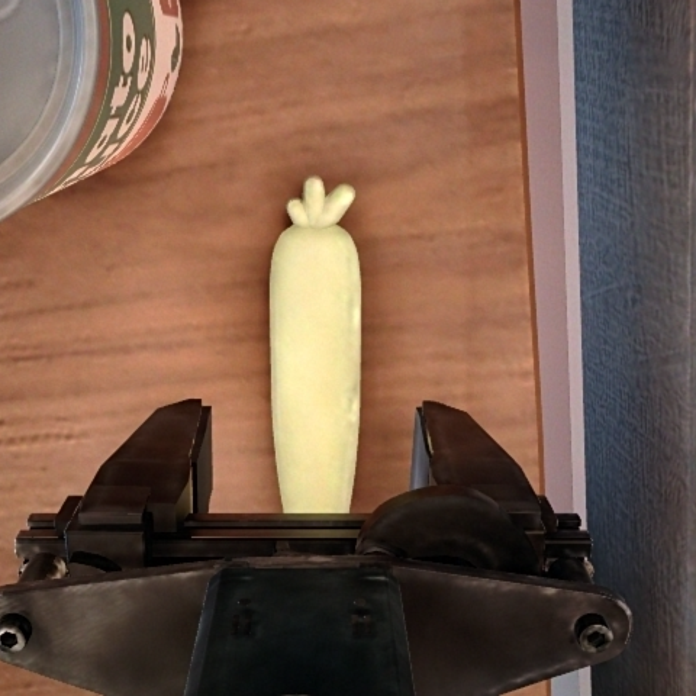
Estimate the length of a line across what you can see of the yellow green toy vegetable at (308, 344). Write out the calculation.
Actual size: about 2.1 cm
Opposite edges: (271, 344), (361, 344)
Size in pixels = 361 - 271 = 90 px
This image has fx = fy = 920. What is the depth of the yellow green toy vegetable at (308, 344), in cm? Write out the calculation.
Depth = focal length * actual size / size in pixels = 920 * 2.1 / 90 = 21.5 cm
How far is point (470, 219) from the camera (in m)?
0.221
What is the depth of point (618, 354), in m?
0.332
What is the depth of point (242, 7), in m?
0.207
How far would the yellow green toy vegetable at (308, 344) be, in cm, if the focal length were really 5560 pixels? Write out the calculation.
Depth = focal length * actual size / size in pixels = 5560 * 2.1 / 90 = 129.7 cm
